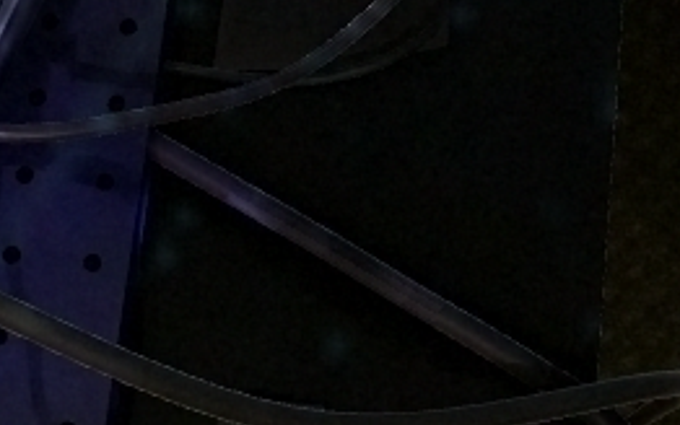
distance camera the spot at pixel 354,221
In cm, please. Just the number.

42.6

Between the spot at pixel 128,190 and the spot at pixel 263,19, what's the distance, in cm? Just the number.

7.2

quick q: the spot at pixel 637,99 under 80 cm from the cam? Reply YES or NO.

NO

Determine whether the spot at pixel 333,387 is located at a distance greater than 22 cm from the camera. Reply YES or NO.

YES

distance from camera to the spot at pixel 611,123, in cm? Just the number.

42.9

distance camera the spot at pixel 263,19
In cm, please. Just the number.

44.3

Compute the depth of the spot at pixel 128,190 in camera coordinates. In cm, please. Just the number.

42.0

